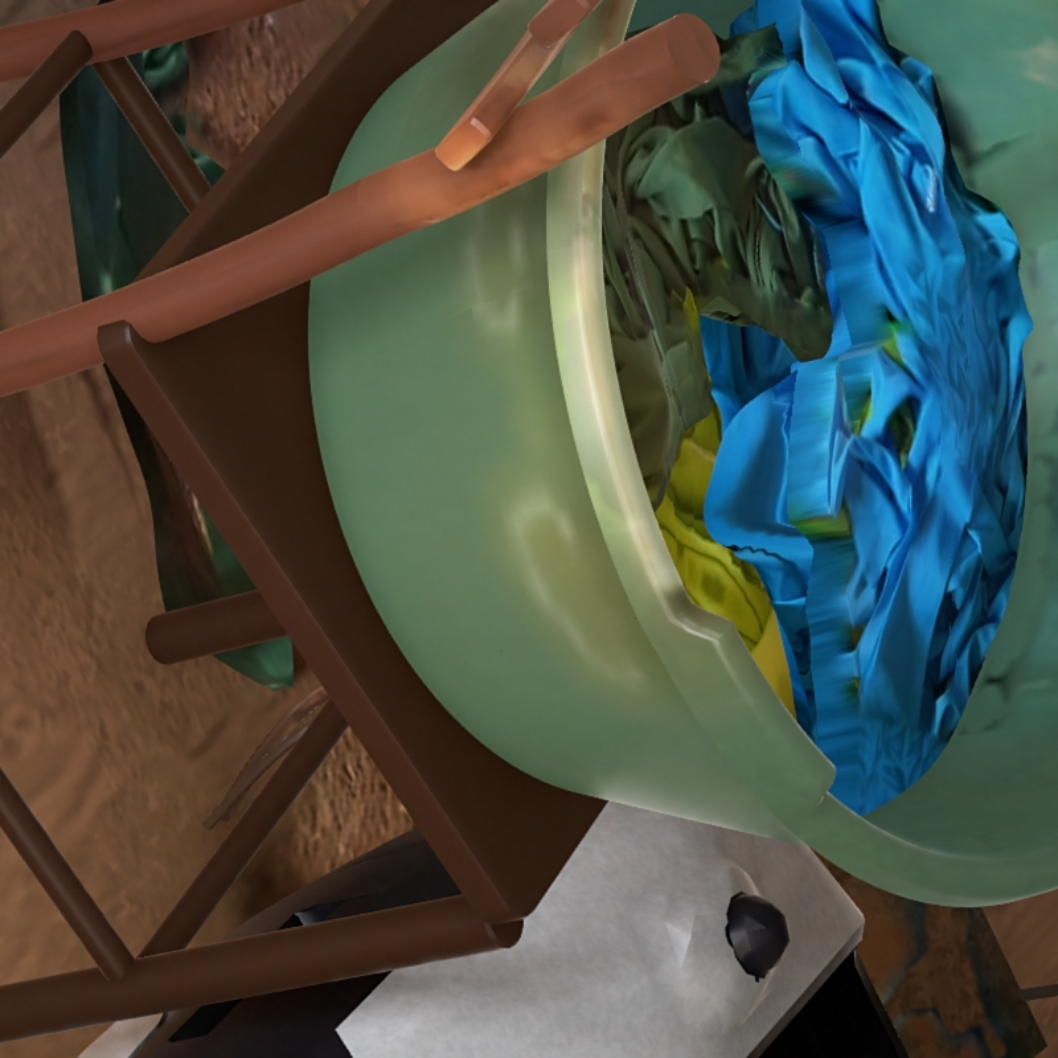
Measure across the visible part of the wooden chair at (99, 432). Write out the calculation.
Actual size ≈ 54.9 cm
Edges: (24, 22), (206, 1005)
Size in pixels = √((206 - 24)² + (1005 - 22)²) = 1000 px
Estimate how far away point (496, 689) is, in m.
2.810
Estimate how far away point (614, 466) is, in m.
2.632
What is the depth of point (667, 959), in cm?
316.3
